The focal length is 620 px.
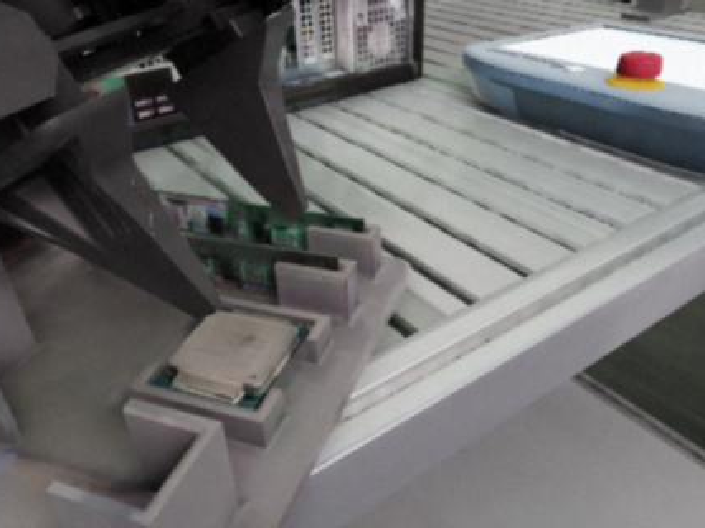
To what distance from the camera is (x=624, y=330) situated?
0.331 metres

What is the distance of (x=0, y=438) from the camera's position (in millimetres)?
231

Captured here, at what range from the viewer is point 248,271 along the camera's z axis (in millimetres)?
300

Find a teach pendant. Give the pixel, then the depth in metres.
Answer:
[695,84], 0.441 metres

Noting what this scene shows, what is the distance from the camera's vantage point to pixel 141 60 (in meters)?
0.204

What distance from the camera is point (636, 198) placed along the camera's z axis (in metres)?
0.401

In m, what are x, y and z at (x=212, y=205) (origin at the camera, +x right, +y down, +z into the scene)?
(-0.076, -0.032, 0.334)

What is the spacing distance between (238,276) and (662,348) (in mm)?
1468

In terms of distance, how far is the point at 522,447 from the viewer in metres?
1.086

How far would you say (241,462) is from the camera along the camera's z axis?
0.723ft

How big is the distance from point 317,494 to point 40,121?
0.159m

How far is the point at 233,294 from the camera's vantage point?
0.308 meters

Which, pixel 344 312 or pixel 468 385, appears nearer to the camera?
pixel 468 385

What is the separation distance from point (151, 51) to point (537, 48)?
17.04 inches

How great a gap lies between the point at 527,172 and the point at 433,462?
23.7cm

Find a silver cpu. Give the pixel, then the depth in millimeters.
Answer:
[253,358], 243 millimeters

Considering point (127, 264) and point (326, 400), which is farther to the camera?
point (326, 400)

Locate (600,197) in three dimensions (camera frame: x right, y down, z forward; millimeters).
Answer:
(158, -43, 397)

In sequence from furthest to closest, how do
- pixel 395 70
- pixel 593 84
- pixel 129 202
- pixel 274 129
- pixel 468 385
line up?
pixel 395 70 → pixel 593 84 → pixel 468 385 → pixel 274 129 → pixel 129 202
